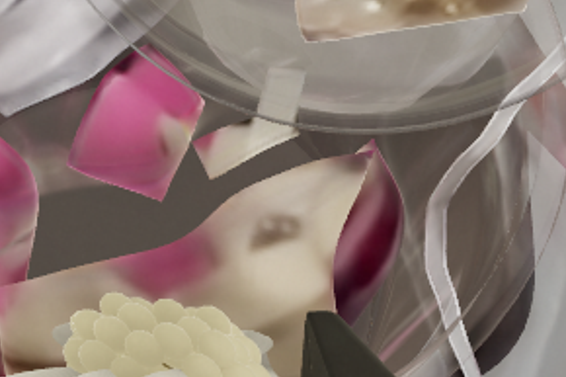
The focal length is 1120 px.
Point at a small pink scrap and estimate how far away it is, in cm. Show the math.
Position in the image: (149, 127)
Opposite edges: (89, 103), (187, 149)
Apparent span = √((187 − 89)² + (149 − 103)²) = 108 px
Actual span ≈ 2.6 cm
Distance = focal length × actual span / apparent span = 1120 × 2.6 / 108 = 27.0 cm
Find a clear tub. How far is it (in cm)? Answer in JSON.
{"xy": [344, 65], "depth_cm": 20.2}
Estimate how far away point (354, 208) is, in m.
0.243
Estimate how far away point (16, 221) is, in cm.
24.3
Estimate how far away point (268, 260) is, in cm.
22.3
